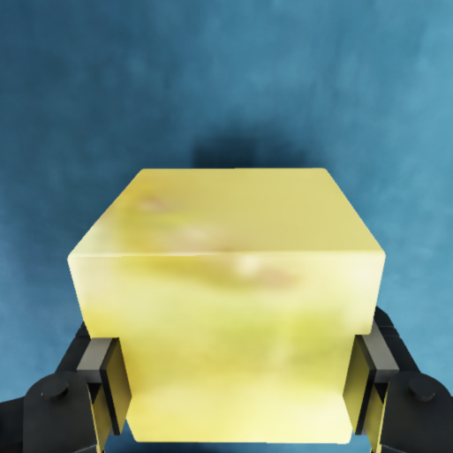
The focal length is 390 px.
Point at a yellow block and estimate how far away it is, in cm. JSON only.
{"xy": [248, 319], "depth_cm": 9.4}
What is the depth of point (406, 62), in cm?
14.4
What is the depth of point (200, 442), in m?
0.255
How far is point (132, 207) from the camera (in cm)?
10.8
